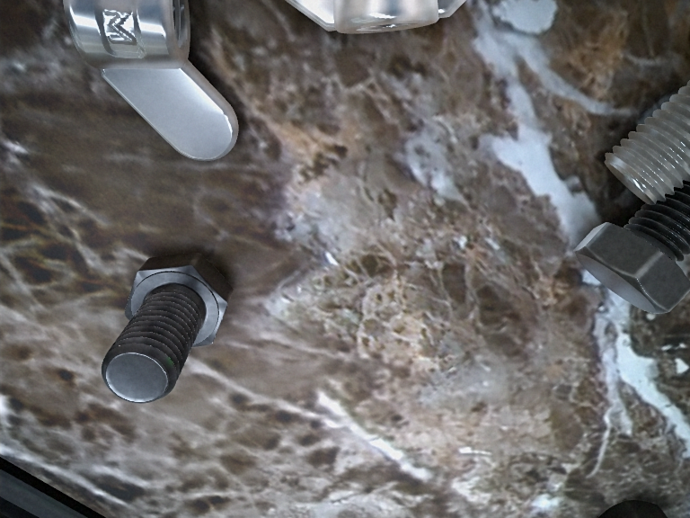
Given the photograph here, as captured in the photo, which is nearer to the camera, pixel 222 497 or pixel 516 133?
pixel 516 133

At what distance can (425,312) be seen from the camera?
0.406 feet

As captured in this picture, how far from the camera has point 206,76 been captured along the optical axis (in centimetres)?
9.9

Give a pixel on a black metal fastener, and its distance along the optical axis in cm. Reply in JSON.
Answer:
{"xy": [159, 301], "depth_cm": 10.0}

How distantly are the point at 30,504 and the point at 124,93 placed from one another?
5.14 inches

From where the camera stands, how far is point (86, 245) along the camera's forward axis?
11.3 centimetres

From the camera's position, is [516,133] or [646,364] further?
[646,364]

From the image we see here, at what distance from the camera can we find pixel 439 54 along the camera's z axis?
0.326 feet

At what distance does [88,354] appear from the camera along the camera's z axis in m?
0.125

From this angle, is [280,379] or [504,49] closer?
[504,49]

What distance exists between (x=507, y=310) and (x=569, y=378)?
30 millimetres

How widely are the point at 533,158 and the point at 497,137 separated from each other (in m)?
0.010

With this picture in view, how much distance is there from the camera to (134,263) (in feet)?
0.377

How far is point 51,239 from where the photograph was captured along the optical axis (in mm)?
112

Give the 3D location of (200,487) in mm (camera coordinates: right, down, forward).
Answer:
(-44, 69, 145)

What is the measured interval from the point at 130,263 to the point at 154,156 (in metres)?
0.028

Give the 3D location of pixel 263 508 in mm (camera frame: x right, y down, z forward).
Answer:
(-25, 78, 149)

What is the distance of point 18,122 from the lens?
0.101 metres
